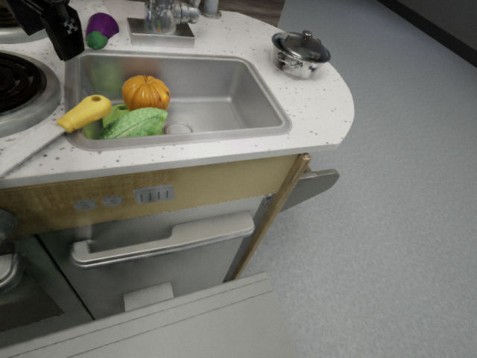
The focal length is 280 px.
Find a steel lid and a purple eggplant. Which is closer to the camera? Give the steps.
Steel lid: at (318, 51), depth: about 42.4 cm
Purple eggplant: at (95, 30), depth: about 37.2 cm
Compare the depths: 37.2 < 42.4
Closer: purple eggplant
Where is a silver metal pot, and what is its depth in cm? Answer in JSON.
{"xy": [285, 65], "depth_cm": 42.9}
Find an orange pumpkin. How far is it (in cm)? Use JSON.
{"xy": [158, 86], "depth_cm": 37.0}
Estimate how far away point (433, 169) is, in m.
1.325
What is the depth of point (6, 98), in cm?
25.7
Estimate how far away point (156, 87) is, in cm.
36.8
